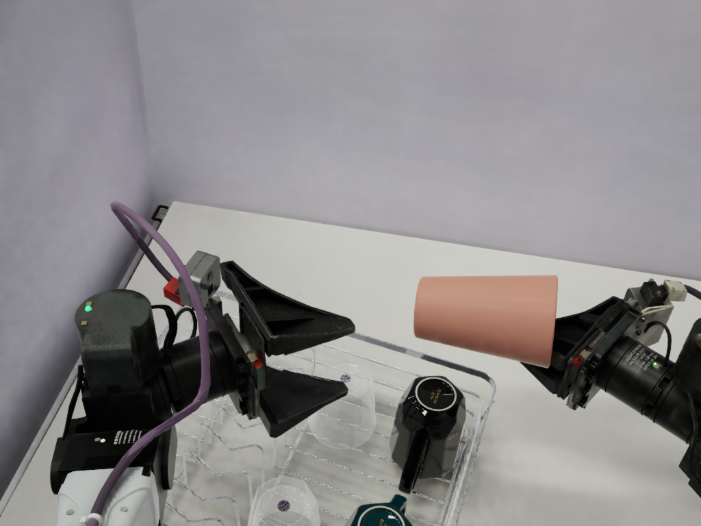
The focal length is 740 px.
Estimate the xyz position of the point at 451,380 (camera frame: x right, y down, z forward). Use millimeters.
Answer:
(138, 161, 1020)

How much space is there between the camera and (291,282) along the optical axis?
3.750 ft

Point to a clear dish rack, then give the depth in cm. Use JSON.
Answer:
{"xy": [458, 485], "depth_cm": 81.5}

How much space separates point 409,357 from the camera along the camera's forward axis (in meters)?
1.04

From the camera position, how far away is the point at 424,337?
2.349 ft

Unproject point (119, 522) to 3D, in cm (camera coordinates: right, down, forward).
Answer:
(-14.8, 16.6, 47.5)

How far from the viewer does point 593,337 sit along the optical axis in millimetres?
699

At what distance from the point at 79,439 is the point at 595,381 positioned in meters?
0.46

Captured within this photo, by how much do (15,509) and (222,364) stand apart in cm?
41.5

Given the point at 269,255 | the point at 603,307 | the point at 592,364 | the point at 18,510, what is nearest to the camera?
the point at 592,364

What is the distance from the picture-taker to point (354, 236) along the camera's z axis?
1.23 m

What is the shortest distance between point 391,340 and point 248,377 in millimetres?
477

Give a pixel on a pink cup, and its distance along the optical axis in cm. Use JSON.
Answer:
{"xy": [450, 314], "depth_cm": 69.2}

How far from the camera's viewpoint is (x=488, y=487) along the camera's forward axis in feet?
2.97

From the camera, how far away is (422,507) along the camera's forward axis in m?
0.88

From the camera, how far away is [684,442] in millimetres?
962

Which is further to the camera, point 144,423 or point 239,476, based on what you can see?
point 239,476

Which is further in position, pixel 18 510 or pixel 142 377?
pixel 18 510

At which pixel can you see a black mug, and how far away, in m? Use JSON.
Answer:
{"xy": [430, 455], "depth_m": 0.846}

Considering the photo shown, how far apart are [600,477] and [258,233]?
0.63m
